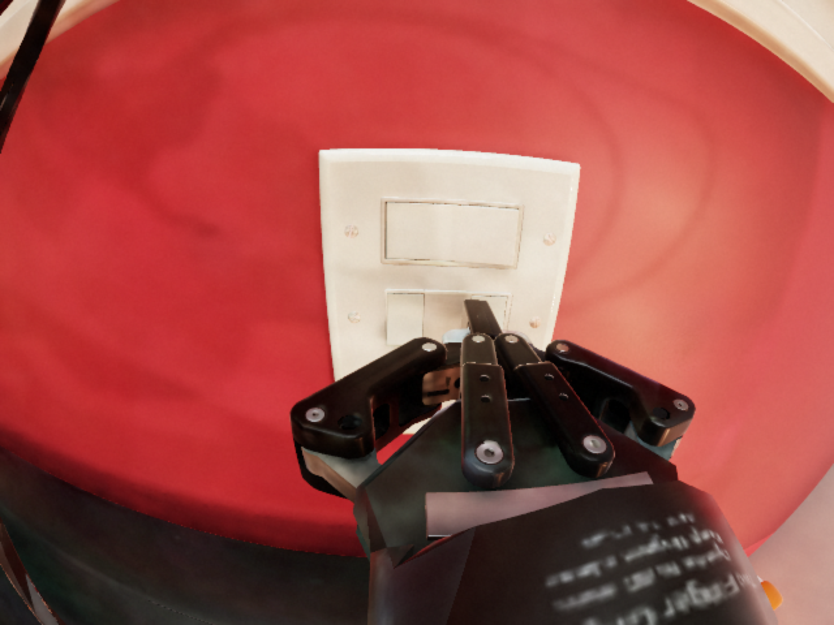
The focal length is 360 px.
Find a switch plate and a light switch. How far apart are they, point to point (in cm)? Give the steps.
Switch plate: pixel (418, 177), depth ≈ 15.3 cm
Light switch: pixel (472, 241), depth ≈ 16.3 cm
Difference across the image ≈ 3.7 cm
Depth difference = 16.3 - 15.3 = 1.0 cm
Distance = √(difference across the image² + depth difference²) = √(3.7² + 1.0²) = 3.8 cm
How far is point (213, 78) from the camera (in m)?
0.13
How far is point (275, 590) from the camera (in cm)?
21.0
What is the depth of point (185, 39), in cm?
12.0
